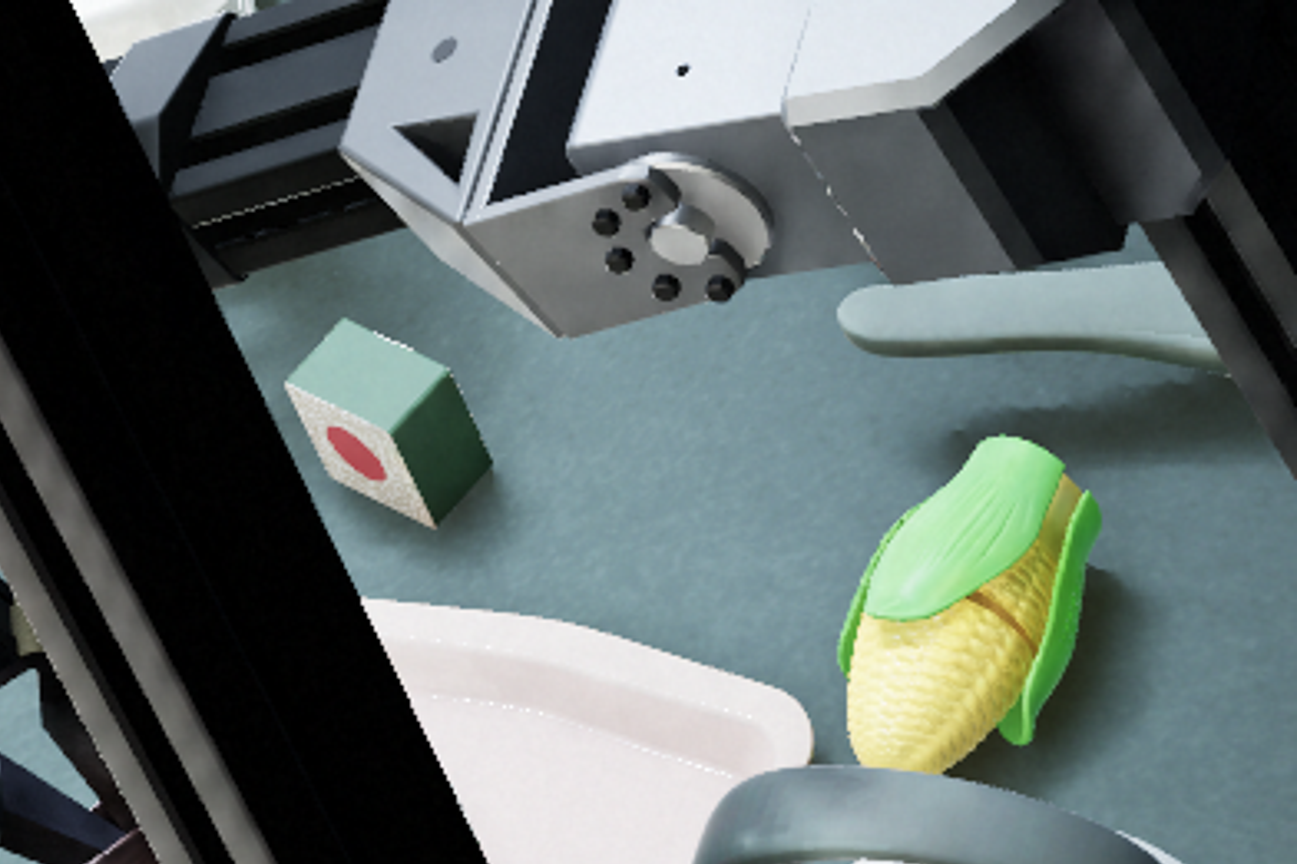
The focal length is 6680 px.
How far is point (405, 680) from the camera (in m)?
1.529
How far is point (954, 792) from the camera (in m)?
1.311
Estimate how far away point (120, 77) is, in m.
1.085
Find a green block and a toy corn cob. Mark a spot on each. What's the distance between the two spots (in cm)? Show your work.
Green block: pixel (388, 455), depth ≈ 154.6 cm
Toy corn cob: pixel (924, 600), depth ≈ 144.8 cm
Offset across the image ≈ 12.2 cm
Depth offset = 154.6 - 144.8 = 9.8 cm
Straight-line distance = sqrt(offset across the image^2 + depth offset^2) = sqrt(12.2^2 + 9.8^2) = 15.6 cm
